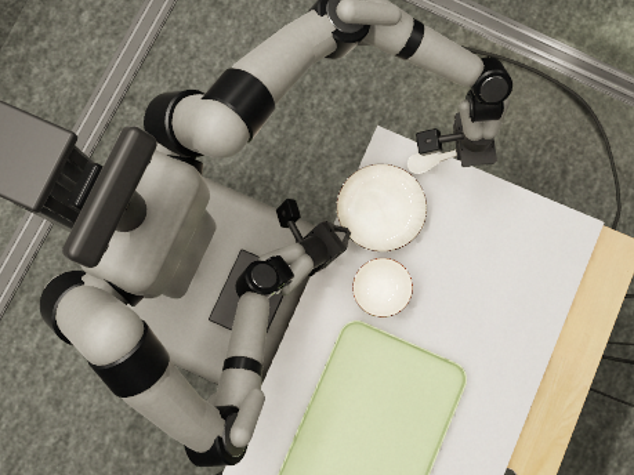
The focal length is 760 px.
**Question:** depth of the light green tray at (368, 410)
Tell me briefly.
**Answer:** 1.48 metres, roughly.

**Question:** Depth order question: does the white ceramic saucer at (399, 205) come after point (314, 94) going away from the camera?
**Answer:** no

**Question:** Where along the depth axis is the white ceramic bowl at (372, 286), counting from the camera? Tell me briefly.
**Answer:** Close to 1.52 metres.

